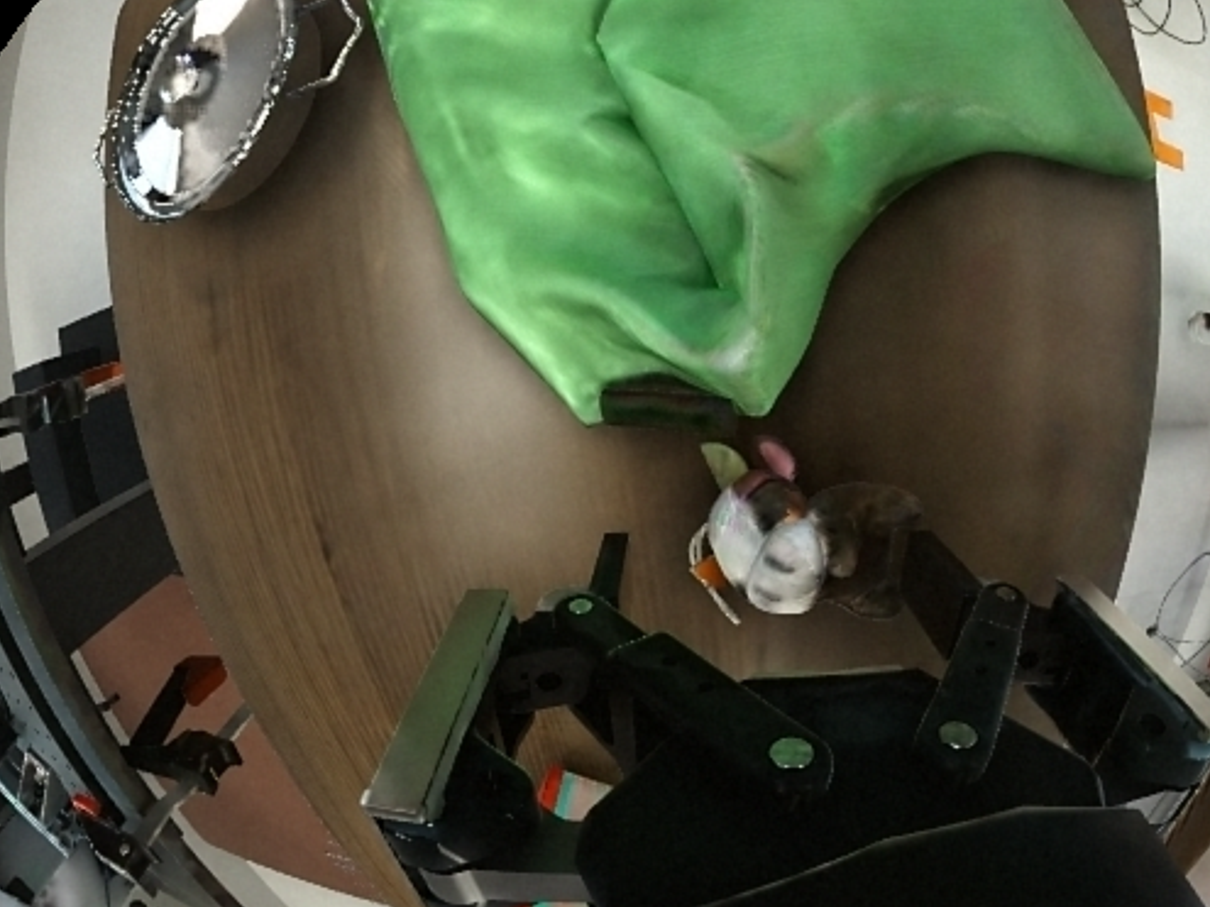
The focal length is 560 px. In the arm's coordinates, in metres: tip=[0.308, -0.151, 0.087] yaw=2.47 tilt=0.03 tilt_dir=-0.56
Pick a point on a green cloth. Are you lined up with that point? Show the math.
Green cloth: at (605, 45)
Spot straight below the gripper: (765, 540)
Offset right in the picture ≈ -0.048 m
Offset up in the picture ≈ 0.150 m
Picture right, in the arm's axes = (cos(yaw), sin(yaw)) = (cos(2.47), sin(2.47)) = (-0.783, 0.622)
Picture up, in the arm's axes = (-sin(yaw), cos(yaw)) = (-0.622, -0.783)
Move = offset right * picture right + offset up * picture up = -0.048 * (-0.783, 0.622) + 0.150 * (-0.622, -0.783) = (-0.056, -0.147) m
Goal = tip + move = (0.308, -0.151) + (-0.056, -0.147) = (0.252, -0.298) m
Length of the move = sqrt((-0.056)^2 + (-0.147)^2) = 0.157 m
Lined up (within 0.02 m)? 0.157 >= 0.02, so no
